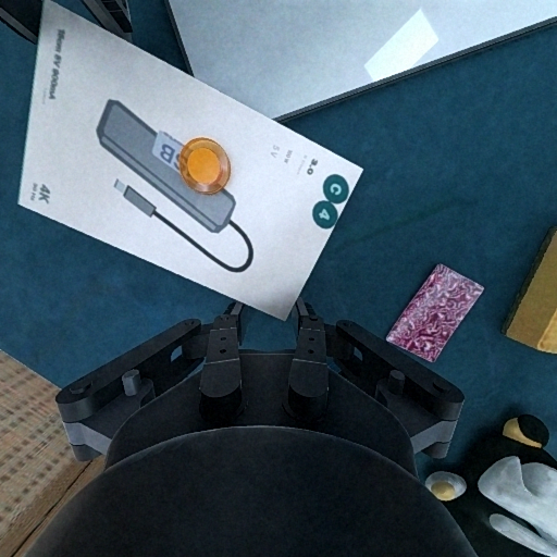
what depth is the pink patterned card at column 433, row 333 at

The depth is 19 centimetres.

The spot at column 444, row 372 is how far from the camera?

Roughly 21 centimetres from the viewpoint.

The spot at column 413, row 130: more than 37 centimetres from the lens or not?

No

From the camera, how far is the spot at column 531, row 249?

That's 18 centimetres.

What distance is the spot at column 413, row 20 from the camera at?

About 14 centimetres.

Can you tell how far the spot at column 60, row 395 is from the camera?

6 centimetres from the camera.

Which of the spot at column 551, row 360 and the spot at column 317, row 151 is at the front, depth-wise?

Closer: the spot at column 317, row 151

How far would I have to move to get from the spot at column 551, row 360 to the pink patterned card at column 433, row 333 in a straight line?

Best guess: 13 centimetres.

